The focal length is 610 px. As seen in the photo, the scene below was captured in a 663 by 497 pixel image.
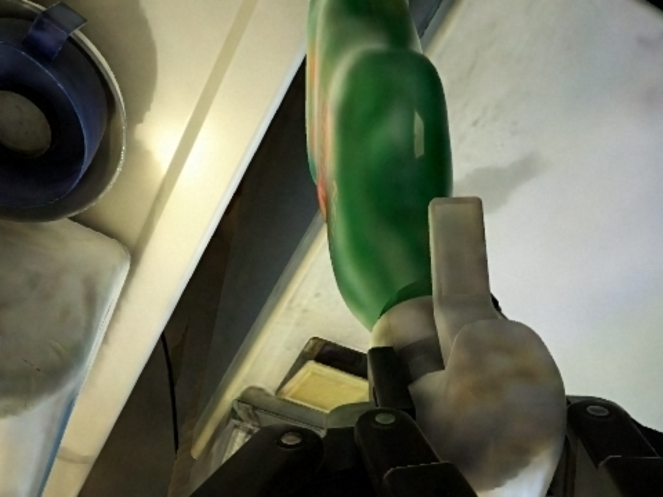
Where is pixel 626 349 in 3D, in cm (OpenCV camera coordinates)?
(31.5, 10.9, 66.1)

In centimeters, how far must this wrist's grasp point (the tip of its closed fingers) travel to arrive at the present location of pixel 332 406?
52.5

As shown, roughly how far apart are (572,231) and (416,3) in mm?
253

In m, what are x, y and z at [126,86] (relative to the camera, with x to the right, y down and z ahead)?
(-0.135, -0.107, 0.399)

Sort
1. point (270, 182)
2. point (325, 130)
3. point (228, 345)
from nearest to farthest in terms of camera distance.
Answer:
point (325, 130)
point (228, 345)
point (270, 182)

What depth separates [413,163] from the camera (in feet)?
0.689

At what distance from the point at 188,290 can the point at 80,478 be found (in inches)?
33.33

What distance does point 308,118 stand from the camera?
1.115 feet

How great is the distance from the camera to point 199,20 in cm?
37.8

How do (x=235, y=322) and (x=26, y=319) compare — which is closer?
(x=26, y=319)

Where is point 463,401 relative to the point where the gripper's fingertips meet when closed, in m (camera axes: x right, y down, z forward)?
(-0.006, -0.008, -0.056)

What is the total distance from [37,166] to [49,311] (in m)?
0.110

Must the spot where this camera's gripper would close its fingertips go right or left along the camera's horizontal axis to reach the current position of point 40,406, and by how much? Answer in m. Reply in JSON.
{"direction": "left", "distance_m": 0.187}

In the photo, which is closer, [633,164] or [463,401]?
[463,401]

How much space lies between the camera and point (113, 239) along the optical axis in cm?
45.8

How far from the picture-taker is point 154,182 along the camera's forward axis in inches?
17.23

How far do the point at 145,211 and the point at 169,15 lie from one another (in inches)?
5.65

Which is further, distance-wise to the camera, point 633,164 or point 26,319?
point 633,164

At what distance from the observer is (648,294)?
2.035 feet

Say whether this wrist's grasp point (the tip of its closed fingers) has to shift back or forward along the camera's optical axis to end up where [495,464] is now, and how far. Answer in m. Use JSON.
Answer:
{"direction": "back", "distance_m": 0.057}

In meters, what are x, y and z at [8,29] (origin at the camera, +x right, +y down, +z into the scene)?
(-0.175, -0.119, 0.328)

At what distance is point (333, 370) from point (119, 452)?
584mm

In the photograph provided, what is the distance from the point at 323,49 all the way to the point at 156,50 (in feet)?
0.532

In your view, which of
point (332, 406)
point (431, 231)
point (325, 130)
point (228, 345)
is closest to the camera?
point (431, 231)

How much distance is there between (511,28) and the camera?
46.6cm

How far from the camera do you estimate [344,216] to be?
0.217 m

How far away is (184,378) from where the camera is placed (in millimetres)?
1221
